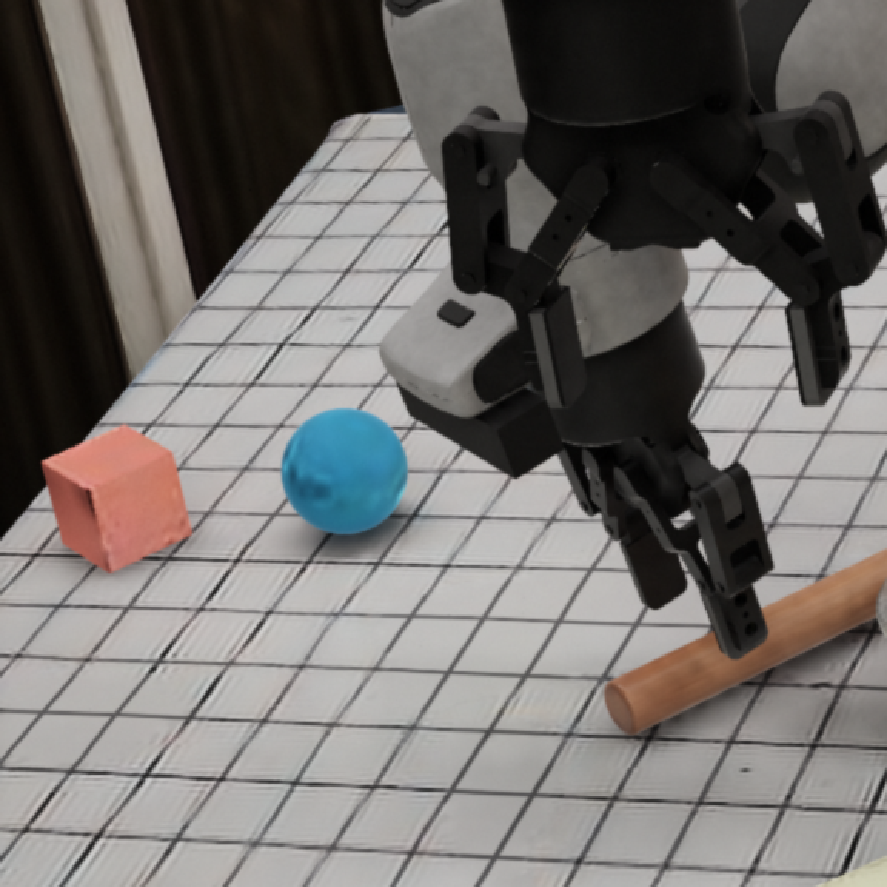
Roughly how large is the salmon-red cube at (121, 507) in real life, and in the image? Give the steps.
Physical span ~ 6.9 cm
Edges: (91, 439), (144, 557)
Span in the image = sqrt((144 - 91)**2 + (557 - 439)**2) = 129 px
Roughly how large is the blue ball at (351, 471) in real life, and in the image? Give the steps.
Physical span ~ 6.2 cm
Edges: (282, 471), (408, 471)
Span in the image = 408 - 282 = 126 px
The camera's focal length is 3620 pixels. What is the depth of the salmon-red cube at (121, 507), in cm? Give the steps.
Depth = focal length * physical span / span in the image = 3620 * 6.9 / 129 = 193.6 cm
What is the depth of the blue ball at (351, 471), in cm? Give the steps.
Depth = focal length * physical span / span in the image = 3620 * 6.2 / 126 = 178.1 cm
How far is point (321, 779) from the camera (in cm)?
161.1
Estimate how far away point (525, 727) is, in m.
1.622
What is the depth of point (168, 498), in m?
1.829
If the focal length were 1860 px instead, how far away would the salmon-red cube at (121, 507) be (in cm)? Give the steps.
Depth = focal length * physical span / span in the image = 1860 * 6.9 / 129 = 99.5 cm
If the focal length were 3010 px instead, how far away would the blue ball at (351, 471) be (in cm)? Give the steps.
Depth = focal length * physical span / span in the image = 3010 * 6.2 / 126 = 148.1 cm
